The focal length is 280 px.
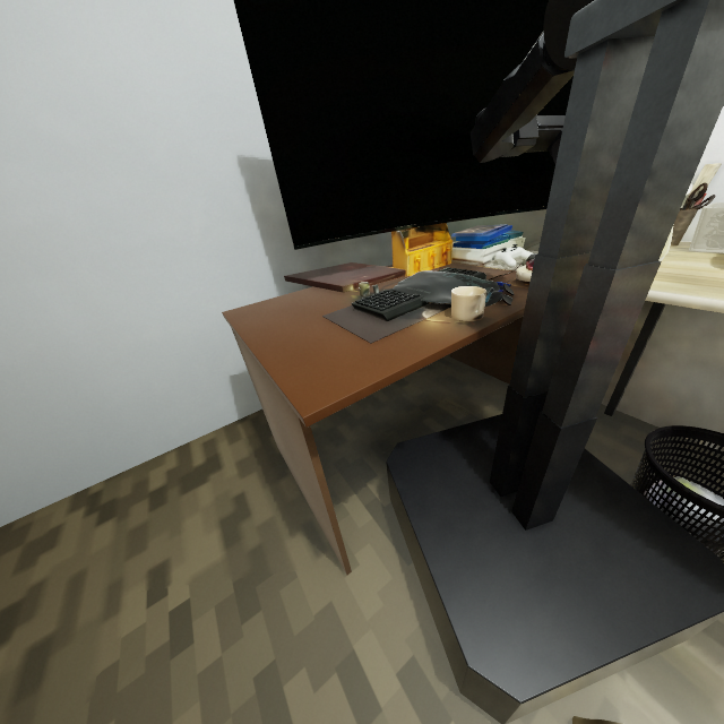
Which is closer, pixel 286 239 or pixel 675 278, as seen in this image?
pixel 675 278

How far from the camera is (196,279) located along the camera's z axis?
1.210 meters

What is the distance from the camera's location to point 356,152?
0.926 meters

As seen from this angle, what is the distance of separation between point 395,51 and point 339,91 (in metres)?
0.194

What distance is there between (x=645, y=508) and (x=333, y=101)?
1424 millimetres

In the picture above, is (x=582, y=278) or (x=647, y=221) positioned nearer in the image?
(x=647, y=221)

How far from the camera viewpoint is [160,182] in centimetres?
103.2

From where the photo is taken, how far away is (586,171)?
39.1 centimetres

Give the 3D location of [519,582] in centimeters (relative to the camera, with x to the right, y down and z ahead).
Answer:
(34.5, 48.1, 60.6)

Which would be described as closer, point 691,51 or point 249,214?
point 691,51

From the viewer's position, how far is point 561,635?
1.738 ft

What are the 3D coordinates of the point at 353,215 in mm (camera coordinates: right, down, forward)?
(-31, -540, 1021)

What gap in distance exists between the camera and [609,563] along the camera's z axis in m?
0.615

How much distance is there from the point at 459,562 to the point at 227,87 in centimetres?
170.8

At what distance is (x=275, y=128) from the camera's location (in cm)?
83.4

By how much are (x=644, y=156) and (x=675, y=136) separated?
0.027 meters

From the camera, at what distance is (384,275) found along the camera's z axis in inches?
42.91
